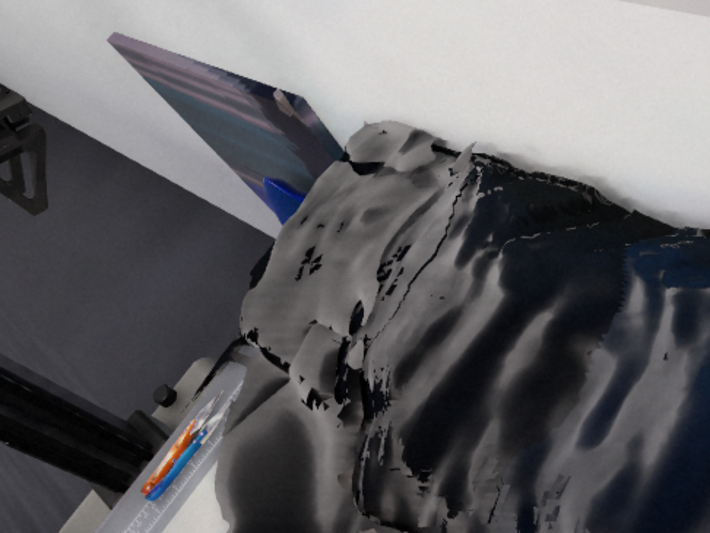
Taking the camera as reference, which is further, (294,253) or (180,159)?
(180,159)

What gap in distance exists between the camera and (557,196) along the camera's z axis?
60.3 centimetres

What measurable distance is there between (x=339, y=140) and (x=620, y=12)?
1.901 feet

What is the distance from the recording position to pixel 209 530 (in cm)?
70.2

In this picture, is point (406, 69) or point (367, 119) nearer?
point (406, 69)

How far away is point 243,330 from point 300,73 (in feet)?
0.979

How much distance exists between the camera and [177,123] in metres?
1.594

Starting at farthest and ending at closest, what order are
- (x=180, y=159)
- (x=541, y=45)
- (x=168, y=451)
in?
(x=180, y=159) > (x=168, y=451) > (x=541, y=45)

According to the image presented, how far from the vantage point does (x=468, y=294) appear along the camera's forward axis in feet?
1.926

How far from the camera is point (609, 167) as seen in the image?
0.602 metres

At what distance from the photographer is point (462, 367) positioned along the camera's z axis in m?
0.560

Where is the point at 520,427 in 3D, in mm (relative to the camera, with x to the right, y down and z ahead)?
(113, 109, 525)

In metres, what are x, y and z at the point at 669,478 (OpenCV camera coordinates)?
(0.176, 0.119, 0.424)

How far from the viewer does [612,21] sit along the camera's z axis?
45.7 cm

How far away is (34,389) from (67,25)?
2.186ft

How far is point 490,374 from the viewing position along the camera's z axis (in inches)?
21.82

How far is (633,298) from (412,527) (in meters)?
0.234
